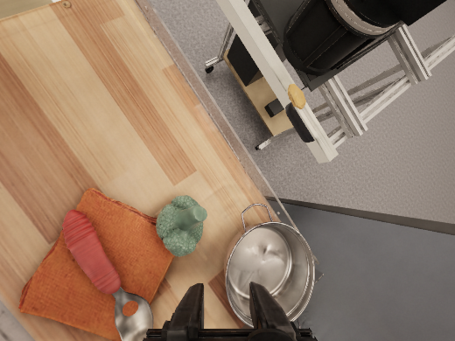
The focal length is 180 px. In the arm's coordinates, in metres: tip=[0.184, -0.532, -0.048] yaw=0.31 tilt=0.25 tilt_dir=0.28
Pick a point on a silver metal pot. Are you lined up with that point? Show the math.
Silver metal pot: pixel (269, 249)
Going straight down, the gripper lands at: (213, 267)
Offset right in the picture ~ 0.068 m
Offset up in the picture ~ 0.014 m
Picture right, in the arm's axes = (cos(yaw), sin(yaw)) = (cos(0.31), sin(0.31)) = (0.952, 0.305)
Picture up, in the arm's axes = (-sin(yaw), cos(yaw)) = (-0.305, 0.952)
Move = offset right * picture right + offset up * picture up = 0.068 * (0.952, 0.305) + 0.014 * (-0.305, 0.952) = (0.060, 0.034) m
Target = tip + move = (0.184, -0.532) + (0.060, 0.034) = (0.244, -0.498) m
Distance to move = sqrt(0.060**2 + 0.034**2) = 0.069 m
Lined up (within 0.02 m)? 0.069 >= 0.02, so no
